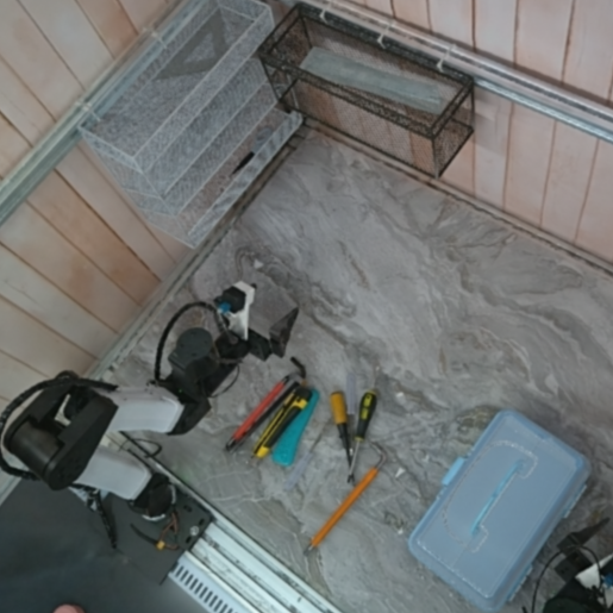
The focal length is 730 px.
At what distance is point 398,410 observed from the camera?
125.1 centimetres

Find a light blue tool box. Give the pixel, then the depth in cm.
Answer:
[529, 487], 103.3 cm

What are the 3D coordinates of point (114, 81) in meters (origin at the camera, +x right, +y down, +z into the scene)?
(-0.289, -0.339, 1.099)

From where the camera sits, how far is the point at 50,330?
52.50 inches

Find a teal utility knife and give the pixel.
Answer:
(287,443)

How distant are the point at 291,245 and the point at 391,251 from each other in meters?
0.198

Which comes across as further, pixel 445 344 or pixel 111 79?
pixel 445 344

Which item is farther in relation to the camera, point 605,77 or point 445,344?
point 445,344

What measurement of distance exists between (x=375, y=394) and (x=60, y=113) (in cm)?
67.8

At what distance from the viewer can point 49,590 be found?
4.168ft

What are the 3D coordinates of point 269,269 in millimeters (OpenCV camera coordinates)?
(-71, -72, 1416)

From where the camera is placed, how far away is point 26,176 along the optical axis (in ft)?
3.481

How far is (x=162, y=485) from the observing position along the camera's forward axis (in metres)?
1.167

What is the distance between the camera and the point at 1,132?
3.433ft

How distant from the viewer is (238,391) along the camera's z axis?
1.332 metres

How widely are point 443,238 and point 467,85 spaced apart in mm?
387

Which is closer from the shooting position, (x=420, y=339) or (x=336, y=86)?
(x=336, y=86)

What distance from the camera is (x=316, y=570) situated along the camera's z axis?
46.55 inches

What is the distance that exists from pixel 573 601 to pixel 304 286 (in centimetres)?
71.7
